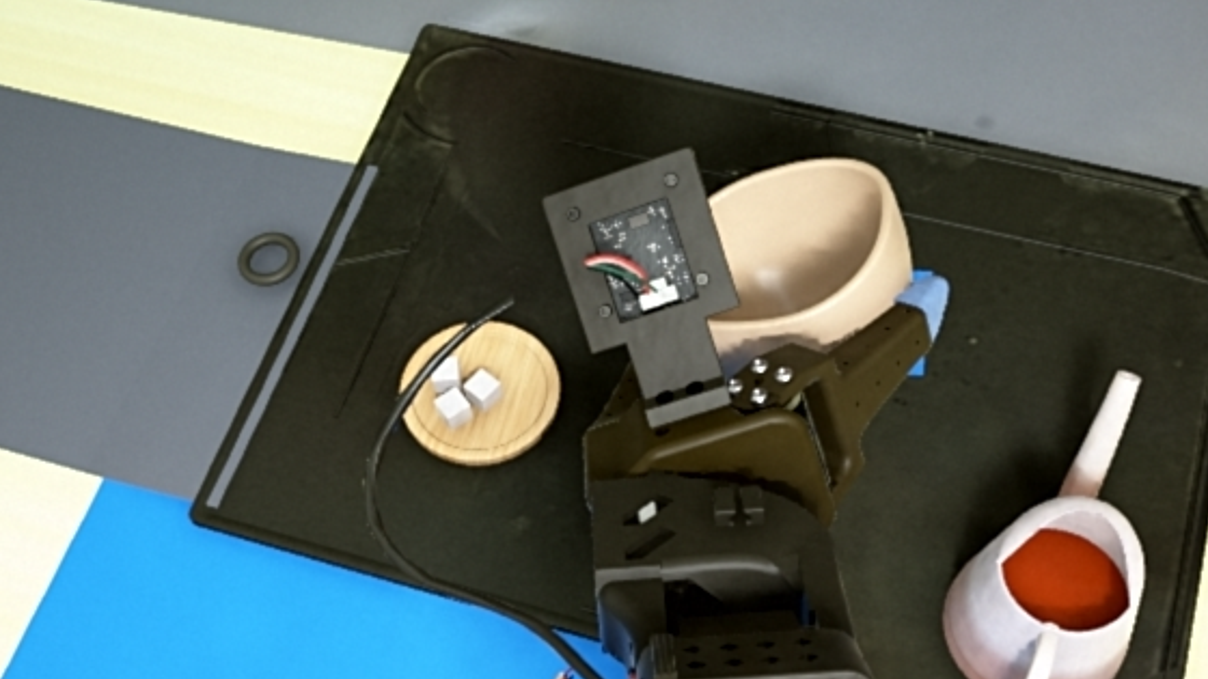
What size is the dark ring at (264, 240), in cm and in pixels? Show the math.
Actual size ≈ 2.5 cm
Edges: (248, 280), (291, 237)
Apparent size = sqrt((291 - 248)^2 + (280 - 237)^2) = 61 px
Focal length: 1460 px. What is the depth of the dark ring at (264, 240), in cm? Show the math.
Depth = focal length * actual size / apparent size = 1460 * 2.5 / 61 = 59.8 cm
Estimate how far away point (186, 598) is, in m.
0.54
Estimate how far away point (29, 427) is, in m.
0.57
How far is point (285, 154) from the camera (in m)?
0.63
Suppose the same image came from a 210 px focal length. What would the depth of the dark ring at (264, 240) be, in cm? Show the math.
Depth = focal length * actual size / apparent size = 210 * 2.5 / 61 = 8.6 cm
